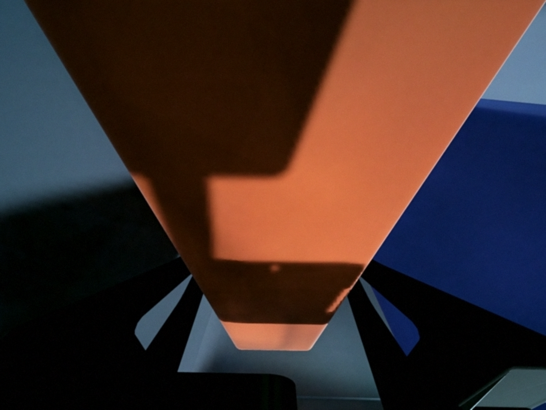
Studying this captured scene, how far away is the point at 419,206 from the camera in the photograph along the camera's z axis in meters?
0.100

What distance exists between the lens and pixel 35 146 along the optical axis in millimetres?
61

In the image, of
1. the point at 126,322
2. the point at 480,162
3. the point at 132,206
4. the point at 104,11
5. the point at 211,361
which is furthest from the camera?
the point at 211,361

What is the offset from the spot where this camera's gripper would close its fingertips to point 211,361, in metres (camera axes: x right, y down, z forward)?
(-0.071, 0.143, 0.064)

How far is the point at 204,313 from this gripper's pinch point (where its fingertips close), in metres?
0.160

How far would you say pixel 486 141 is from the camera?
6.9cm

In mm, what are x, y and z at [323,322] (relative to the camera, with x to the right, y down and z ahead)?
(31, 72, 97)

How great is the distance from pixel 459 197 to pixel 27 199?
186 mm

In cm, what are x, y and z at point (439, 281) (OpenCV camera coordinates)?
(9.1, 4.2, 8.7)

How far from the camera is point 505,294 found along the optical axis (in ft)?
0.205

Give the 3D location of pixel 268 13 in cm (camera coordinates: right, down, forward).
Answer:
(-0.1, -2.5, 2.1)

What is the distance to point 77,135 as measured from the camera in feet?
0.239

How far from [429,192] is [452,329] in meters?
0.078

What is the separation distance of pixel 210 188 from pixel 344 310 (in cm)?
25.7

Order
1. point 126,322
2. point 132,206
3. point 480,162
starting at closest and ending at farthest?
point 126,322 < point 480,162 < point 132,206

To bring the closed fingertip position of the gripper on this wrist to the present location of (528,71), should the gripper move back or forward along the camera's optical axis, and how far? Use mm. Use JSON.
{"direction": "forward", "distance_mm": 23}

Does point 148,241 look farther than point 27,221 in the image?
Yes

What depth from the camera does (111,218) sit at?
3.53 inches

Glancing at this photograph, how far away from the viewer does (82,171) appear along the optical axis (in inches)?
2.98

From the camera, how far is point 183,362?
0.163m

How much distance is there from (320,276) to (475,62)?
0.064 m

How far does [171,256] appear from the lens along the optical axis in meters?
0.140

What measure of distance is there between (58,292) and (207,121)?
0.108 metres

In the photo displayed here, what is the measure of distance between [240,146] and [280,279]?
5.4 cm

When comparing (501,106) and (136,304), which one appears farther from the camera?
(501,106)

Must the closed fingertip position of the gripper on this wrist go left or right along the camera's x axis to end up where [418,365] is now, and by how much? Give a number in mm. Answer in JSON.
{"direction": "right", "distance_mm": 47}

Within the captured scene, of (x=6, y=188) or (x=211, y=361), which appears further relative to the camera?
(x=211, y=361)
